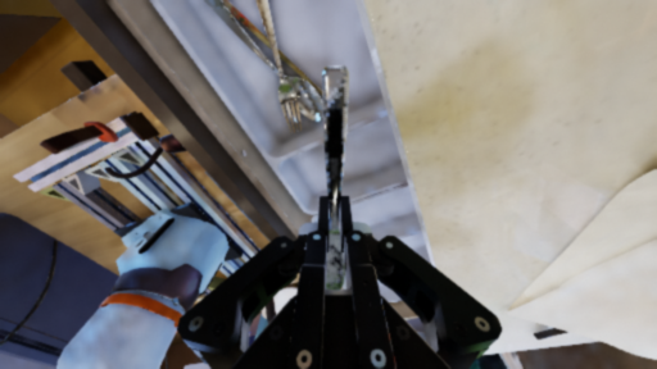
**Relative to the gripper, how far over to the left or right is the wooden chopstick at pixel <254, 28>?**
94 millimeters left

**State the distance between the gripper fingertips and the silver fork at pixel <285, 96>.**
204 millimeters

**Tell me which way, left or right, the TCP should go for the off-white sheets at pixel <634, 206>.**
Right

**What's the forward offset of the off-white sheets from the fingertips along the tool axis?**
33 millimeters

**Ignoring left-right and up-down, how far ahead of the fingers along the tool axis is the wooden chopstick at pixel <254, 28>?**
188 millimeters

